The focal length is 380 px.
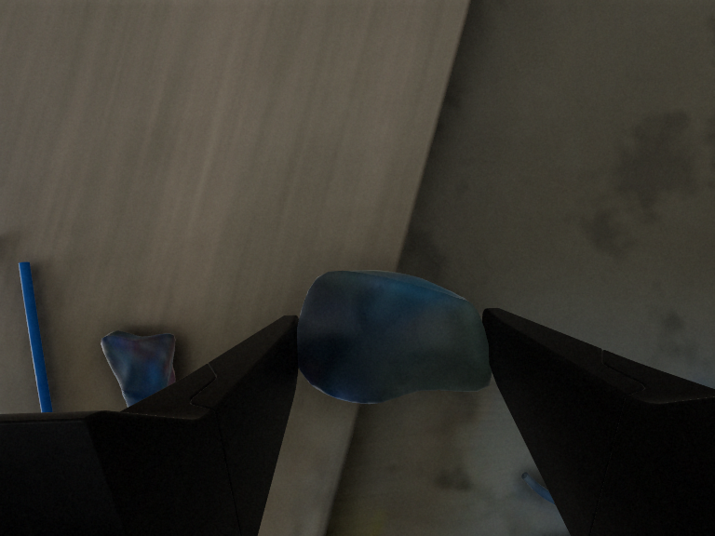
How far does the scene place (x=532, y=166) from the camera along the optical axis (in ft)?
0.61

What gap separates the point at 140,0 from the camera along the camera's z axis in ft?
0.52

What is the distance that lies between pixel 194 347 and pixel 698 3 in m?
0.29

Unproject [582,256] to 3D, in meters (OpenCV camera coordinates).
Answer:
(0.110, -0.006, 0.184)

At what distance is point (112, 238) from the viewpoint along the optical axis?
15.6cm

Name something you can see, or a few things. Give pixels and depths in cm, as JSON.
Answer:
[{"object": "long blue wire", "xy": [38, 349], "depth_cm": 15.1}]

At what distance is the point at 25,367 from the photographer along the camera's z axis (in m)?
0.15

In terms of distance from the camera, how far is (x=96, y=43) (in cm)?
15.7

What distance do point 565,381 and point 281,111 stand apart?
0.14 meters

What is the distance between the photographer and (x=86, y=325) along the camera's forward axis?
15.5cm

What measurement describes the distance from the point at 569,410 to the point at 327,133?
0.13 m

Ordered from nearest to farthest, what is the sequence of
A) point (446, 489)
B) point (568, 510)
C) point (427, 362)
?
point (568, 510) < point (427, 362) < point (446, 489)

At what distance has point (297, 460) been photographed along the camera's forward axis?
6.10 inches

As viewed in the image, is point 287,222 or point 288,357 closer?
point 288,357

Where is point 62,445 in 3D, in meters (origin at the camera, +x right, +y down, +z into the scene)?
(-0.028, 0.017, 0.035)

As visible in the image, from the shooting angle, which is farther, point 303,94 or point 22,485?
point 303,94

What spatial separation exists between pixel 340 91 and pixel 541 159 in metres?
0.10

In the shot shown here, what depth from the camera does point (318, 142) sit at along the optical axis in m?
0.16
